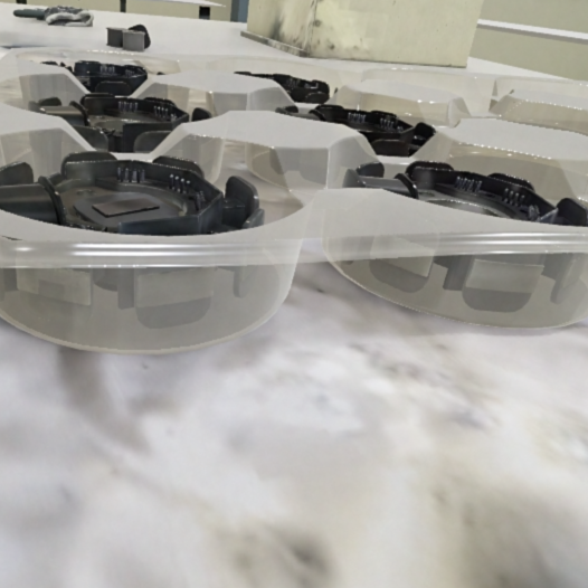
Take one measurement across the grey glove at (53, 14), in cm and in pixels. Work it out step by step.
Physical size ~ 12.9 cm
Edges: (13, 12), (93, 17)
Size in the image = sqrt((93 - 13)**2 + (17 - 12)**2) = 80 px
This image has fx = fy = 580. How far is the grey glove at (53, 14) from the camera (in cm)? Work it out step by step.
Distance from the camera = focal length * physical size / size in the image = 580 * 12.9 / 80 = 93.5 cm
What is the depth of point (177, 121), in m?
0.256
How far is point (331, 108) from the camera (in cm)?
31.8
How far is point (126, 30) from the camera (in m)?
0.688
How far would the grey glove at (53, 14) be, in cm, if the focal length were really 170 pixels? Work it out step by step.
Distance from the camera = focal length * physical size / size in the image = 170 * 12.9 / 80 = 27.4 cm
